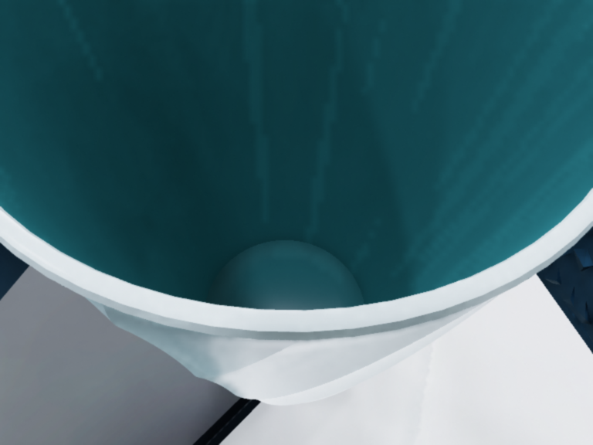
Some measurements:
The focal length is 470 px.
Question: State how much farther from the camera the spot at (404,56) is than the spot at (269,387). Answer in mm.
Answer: 26

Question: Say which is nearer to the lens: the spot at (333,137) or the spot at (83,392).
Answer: spot at (333,137)

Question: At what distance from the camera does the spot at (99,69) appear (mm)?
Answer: 87

